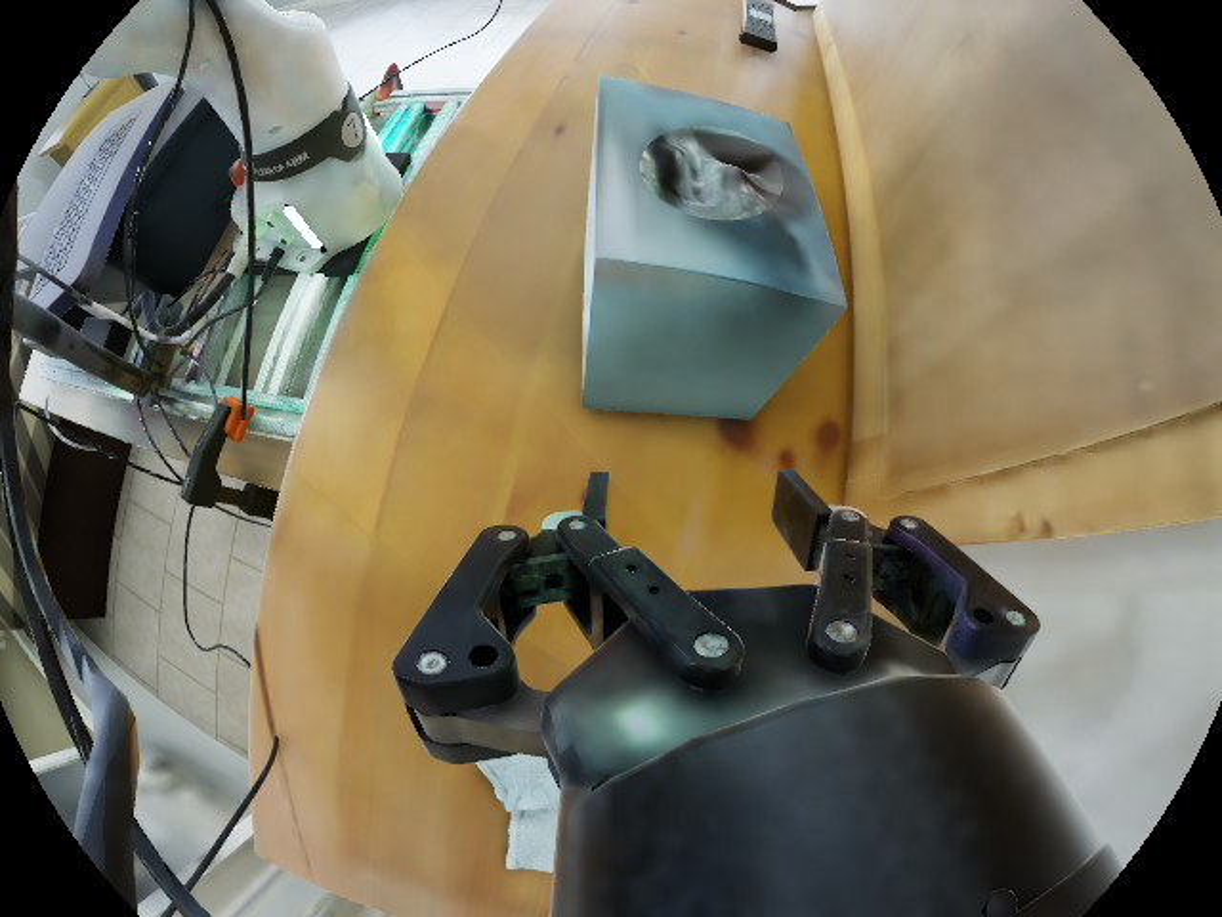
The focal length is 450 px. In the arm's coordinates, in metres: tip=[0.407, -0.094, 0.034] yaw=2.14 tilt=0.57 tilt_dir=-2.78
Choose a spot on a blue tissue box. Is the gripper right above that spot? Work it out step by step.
Blue tissue box: at (673, 293)
Spot straight below the gripper: (642, 511)
Offset right in the image: about -0.006 m (as if seen from straight overhead; perspective puts the point's pixel right of the landing spot)
Offset up in the image: about 0.081 m
Image right, in the arm's axes = (cos(yaw), sin(yaw)) = (cos(2.14), sin(2.14)) = (-0.539, 0.842)
Image up, in the arm's axes = (-sin(yaw), cos(yaw)) = (-0.842, -0.539)
Move = offset right * image right + offset up * image up = -0.006 * (-0.539, 0.842) + 0.081 * (-0.842, -0.539) = (-0.065, -0.049) m
Target = tip + move = (0.407, -0.094) + (-0.065, -0.049) = (0.342, -0.143) m
Length of the move = sqrt((-0.065)^2 + (-0.049)^2) = 0.081 m
Lined up (within 0.02 m)? 0.081 >= 0.02, so no
